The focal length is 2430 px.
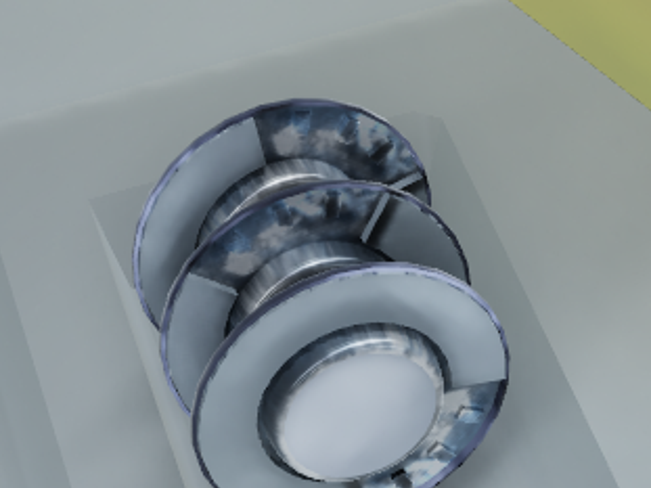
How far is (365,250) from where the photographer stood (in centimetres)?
24.0

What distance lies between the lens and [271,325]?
227mm

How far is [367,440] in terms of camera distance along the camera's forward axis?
9.32 inches

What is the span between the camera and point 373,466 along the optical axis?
23.9 centimetres

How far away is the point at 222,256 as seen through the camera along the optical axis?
0.775 feet

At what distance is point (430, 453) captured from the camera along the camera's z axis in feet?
0.799

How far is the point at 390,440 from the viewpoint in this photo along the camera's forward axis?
238 millimetres

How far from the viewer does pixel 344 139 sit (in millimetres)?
246

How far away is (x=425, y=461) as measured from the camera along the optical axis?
24.5cm
